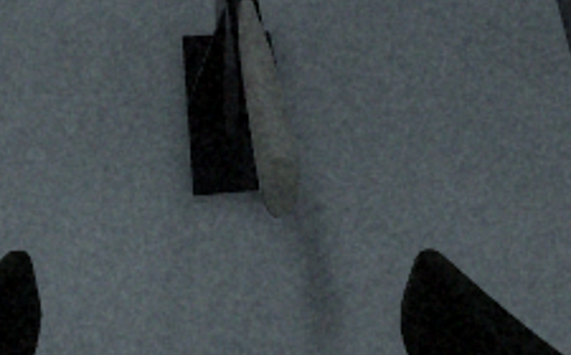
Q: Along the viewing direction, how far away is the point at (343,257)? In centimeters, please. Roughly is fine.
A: It's 40 cm away.
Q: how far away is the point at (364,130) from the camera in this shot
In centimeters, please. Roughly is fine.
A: Around 45 cm.
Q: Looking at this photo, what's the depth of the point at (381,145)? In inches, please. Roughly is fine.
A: About 18 in from the camera.
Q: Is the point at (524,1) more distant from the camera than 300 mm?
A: Yep.
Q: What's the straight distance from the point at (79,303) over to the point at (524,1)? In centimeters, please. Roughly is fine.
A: I get 49 cm.
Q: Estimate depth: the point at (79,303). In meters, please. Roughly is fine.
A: Maybe 0.36 m.
